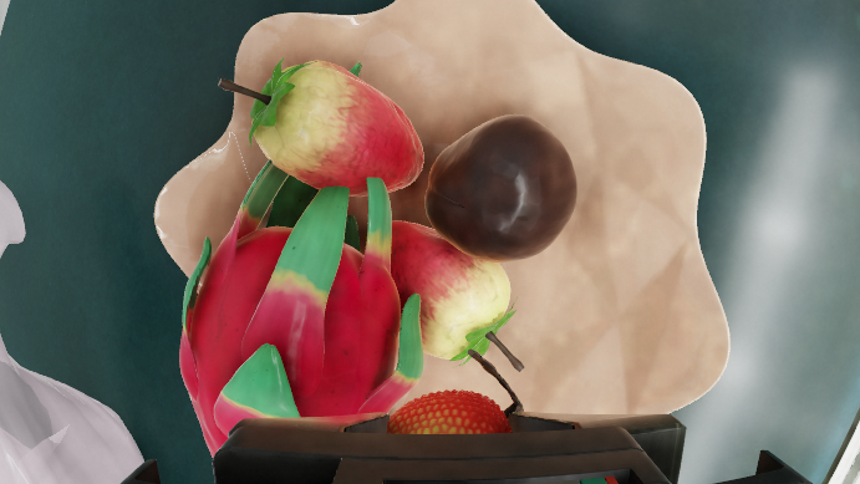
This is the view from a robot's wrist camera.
How far do the arm's fingertips sit from the dark purple fruit @ 522,176, in mm?
Approx. 89 mm.
vertical gripper-frame offset to the red dragon fruit @ 313,319, in mm?
Up by 30 mm.
Test item: indicate whether the strawberry @ 347,141 is located left or right of the gripper.
Left.
Estimate how far the red dragon fruit @ 313,319 sits to the left or right of the gripper tips. In mm, please.
Left by 46 mm.
Need depth of the strawberry @ 347,141 from the camera. In mm, please.
Approx. 197 mm.
In the gripper's own coordinates, how far up or down is the crumpled pale pink sheet @ 1,462 from its approach axis, in mm?
Down by 72 mm.
